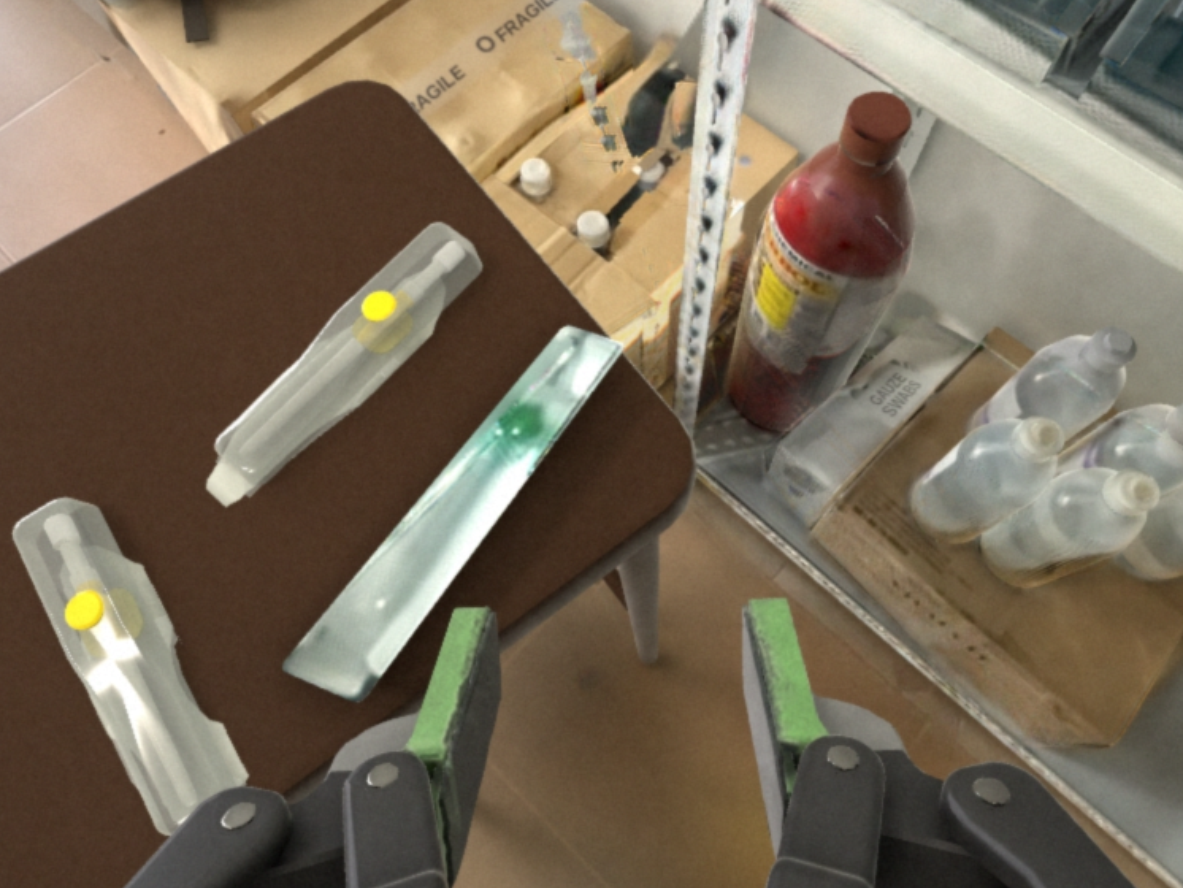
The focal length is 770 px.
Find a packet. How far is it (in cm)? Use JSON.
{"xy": [497, 476], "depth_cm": 24.7}
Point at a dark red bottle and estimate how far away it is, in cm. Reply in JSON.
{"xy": [807, 324], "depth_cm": 72.2}
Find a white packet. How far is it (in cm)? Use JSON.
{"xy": [130, 704], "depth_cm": 23.7}
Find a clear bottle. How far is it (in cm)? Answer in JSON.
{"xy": [1082, 514], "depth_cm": 60.9}
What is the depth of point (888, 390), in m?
0.85
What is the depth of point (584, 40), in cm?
91.3
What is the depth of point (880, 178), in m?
0.60
